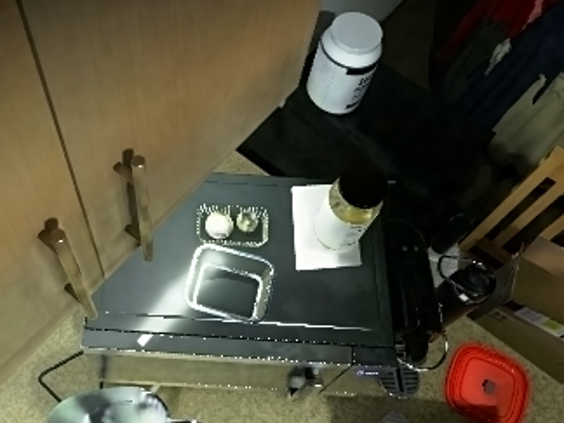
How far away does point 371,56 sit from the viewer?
1.436m

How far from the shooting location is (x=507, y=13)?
5.989 feet

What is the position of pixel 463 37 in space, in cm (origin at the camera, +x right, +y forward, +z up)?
(57.2, 199.5, 56.4)

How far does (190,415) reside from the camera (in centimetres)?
117.2

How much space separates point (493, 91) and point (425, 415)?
3.483 feet

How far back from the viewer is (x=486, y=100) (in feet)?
6.257

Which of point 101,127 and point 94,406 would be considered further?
point 94,406

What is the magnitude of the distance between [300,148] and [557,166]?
1.878ft

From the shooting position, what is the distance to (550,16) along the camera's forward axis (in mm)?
1702

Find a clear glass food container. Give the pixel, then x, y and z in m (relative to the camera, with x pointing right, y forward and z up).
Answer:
[248,281], at (-0.062, 1.002, -0.120)

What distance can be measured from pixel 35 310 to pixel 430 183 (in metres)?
1.188

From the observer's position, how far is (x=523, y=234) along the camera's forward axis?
83.02 inches

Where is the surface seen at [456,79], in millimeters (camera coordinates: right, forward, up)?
(552, 2001, 430)

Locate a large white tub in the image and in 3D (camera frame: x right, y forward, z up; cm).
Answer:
[335, 86], at (12.5, 149.8, 31.5)

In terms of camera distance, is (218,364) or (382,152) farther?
(382,152)

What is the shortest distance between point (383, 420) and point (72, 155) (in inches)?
39.49

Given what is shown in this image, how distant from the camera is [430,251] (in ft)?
5.540

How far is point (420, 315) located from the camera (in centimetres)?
110.3
